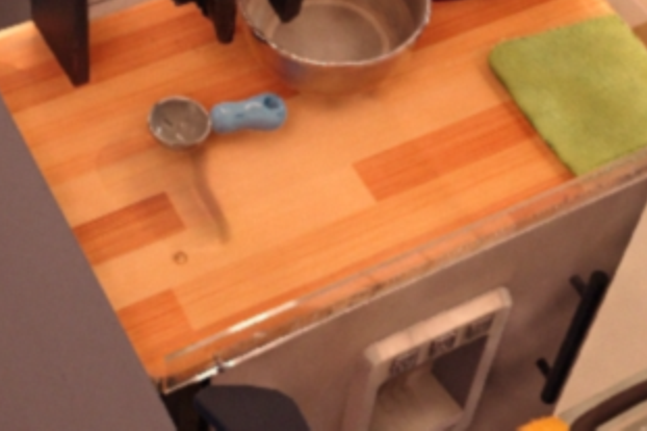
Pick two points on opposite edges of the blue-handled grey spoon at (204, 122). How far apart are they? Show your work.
True span ≈ 8.0 cm
Opposite edges: (148, 124), (284, 121)
Span in pixels = √((284 - 148)² + (124 - 121)²) = 136 px
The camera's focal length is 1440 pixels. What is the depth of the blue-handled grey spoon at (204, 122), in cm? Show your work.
Depth = focal length · true span / span in pixels = 1440 · 8.0 / 136 = 84.7 cm
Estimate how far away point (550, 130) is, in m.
0.88
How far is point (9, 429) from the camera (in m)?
0.49
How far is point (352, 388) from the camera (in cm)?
94.7
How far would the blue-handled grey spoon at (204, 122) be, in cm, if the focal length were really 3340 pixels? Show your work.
Depth = focal length · true span / span in pixels = 3340 · 8.0 / 136 = 196.5 cm
